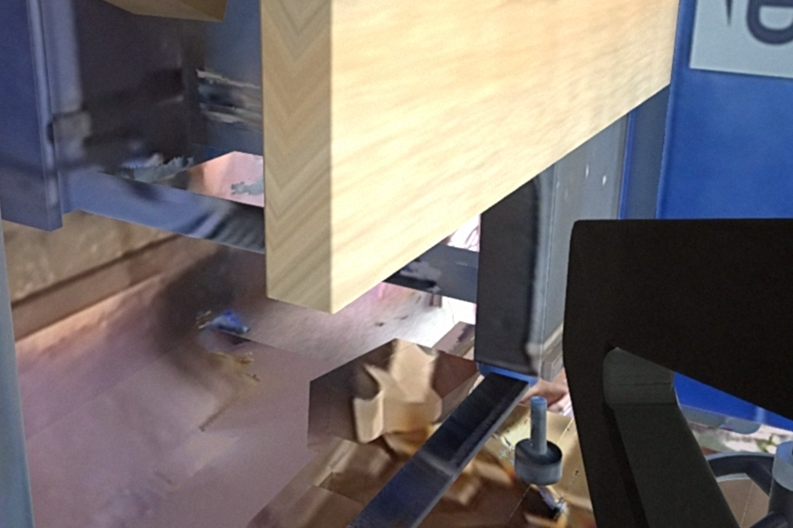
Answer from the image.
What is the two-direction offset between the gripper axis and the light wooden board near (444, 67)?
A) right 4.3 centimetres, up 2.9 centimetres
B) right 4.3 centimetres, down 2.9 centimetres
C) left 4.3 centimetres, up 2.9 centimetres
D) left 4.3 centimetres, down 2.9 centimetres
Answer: B
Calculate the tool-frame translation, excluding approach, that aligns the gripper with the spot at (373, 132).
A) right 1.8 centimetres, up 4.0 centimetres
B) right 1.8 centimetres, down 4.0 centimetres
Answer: B
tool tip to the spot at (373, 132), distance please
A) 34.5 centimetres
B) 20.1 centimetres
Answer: B
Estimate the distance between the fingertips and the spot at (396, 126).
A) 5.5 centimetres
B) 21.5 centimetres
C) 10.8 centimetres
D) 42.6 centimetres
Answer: B
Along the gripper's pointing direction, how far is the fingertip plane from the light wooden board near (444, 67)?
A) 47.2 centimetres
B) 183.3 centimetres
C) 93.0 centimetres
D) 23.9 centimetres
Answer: D
